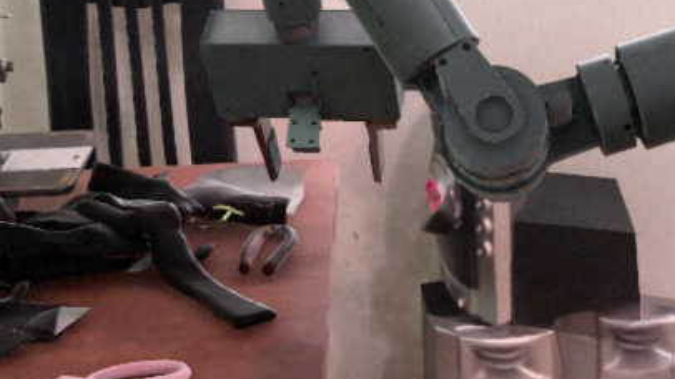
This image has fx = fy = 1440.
Depth ordering question: the point at column 230, row 80 in front of the point at column 162, row 78 relative to the camera?
yes
Taking depth into account, what's the distance between the point at column 50, row 216 and the pliers @ column 290, row 243?
22 centimetres
Now find how far the point at column 384, row 40 is from the point at column 230, row 80.
21 centimetres
Distance from the point at column 83, row 117 to the point at column 162, row 78?
13 centimetres
How far is the pliers @ column 290, row 243 from me, looking through this camera?
134 centimetres
